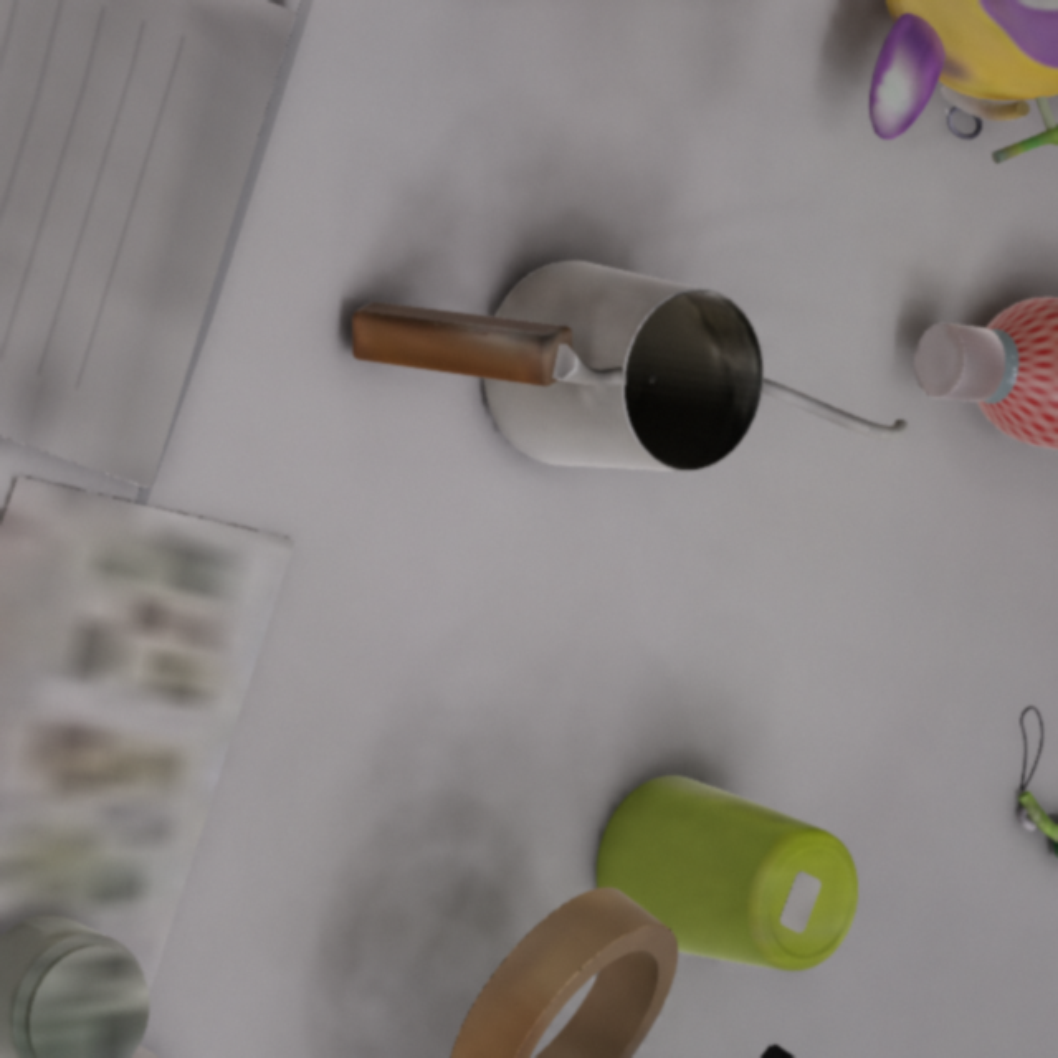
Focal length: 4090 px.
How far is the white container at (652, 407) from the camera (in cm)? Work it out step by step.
Real span ≈ 7.3 cm
Edge pixels: (625, 467), (636, 273)
Span in pixels = √((636 - 625)² + (467 - 273)²) = 194 px
Depth = focal length × real span / span in pixels = 4090 × 7.3 / 194 = 153.9 cm
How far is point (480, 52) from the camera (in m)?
1.527
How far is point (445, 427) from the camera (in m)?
1.538
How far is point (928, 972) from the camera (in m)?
1.729
